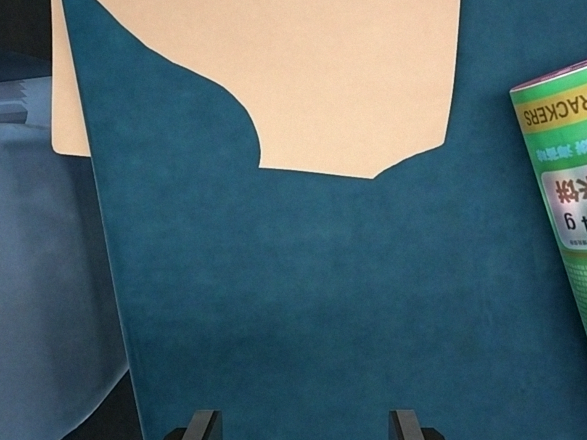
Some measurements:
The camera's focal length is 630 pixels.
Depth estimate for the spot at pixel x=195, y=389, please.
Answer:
34.8 cm
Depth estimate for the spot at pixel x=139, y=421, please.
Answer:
78.5 cm
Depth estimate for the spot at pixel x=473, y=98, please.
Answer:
32.0 cm
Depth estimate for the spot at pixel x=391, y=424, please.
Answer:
17.3 cm
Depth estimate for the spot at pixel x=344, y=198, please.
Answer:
33.0 cm
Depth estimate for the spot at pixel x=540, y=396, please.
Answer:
34.0 cm
